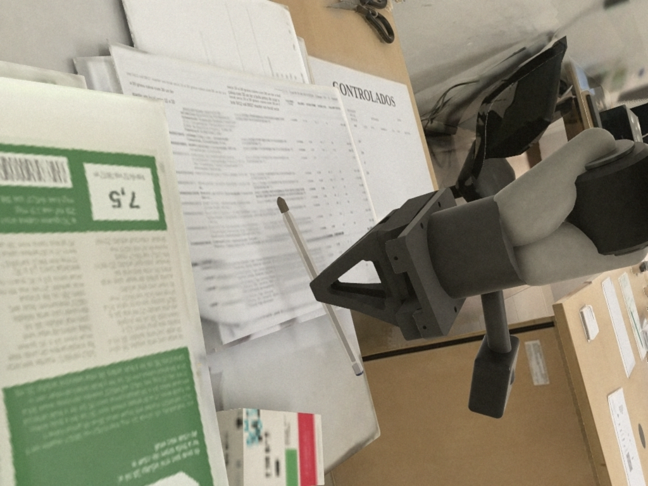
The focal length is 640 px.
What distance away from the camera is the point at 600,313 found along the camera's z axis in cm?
179.7

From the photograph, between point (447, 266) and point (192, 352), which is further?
point (447, 266)

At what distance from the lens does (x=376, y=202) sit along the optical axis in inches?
32.33

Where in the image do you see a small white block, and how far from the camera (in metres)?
(586, 312), 1.572 metres

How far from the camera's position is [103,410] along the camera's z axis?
10.87 inches

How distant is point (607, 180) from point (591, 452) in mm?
1292

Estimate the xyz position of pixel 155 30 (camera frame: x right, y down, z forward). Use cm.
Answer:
(-12.6, -16.0, 48.5)

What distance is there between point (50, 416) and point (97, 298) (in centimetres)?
5.4

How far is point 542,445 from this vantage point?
4.994 feet

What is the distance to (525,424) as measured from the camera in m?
1.539

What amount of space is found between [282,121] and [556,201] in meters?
0.294

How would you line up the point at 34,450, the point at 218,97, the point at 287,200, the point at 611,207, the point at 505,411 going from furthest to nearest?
1. the point at 505,411
2. the point at 287,200
3. the point at 218,97
4. the point at 611,207
5. the point at 34,450

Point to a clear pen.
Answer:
(288,215)

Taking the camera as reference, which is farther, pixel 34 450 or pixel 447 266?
pixel 447 266

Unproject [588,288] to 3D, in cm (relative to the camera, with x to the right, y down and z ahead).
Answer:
(71.2, 12.4, 173.6)

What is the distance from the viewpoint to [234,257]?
486 mm

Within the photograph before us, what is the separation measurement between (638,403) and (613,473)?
0.546 meters

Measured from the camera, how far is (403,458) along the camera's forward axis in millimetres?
1716

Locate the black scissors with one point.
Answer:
[389,38]

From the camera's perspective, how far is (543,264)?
1.196ft
